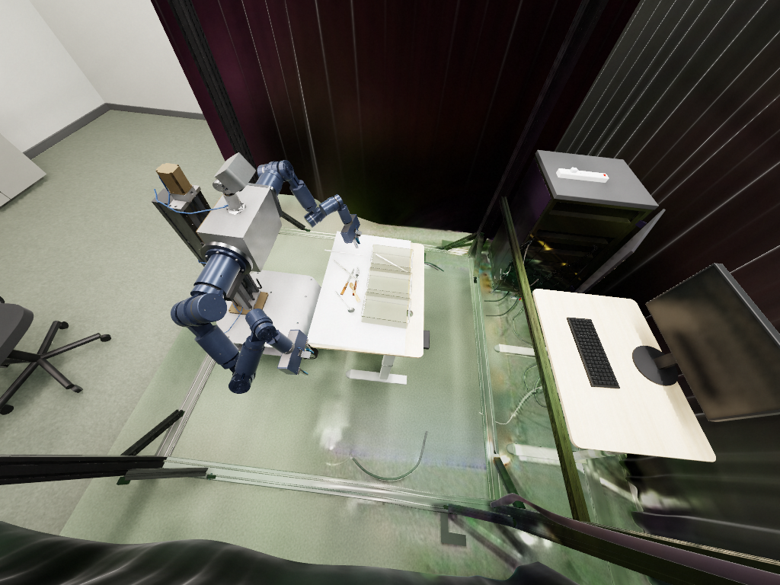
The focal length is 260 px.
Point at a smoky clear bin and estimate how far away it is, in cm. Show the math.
Pixel: (400, 311)
Opposite edges: (362, 306), (410, 314)
Size in the image = sqrt((410 - 362)^2 + (314 - 306)^2) = 49 px
Physical size: about 27.0 cm
Distance from the camera = focal length * physical size / size in the image = 260 * 27.0 / 49 = 143.3 cm
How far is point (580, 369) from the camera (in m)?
1.22
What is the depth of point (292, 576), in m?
1.17
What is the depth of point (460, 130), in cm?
197.1
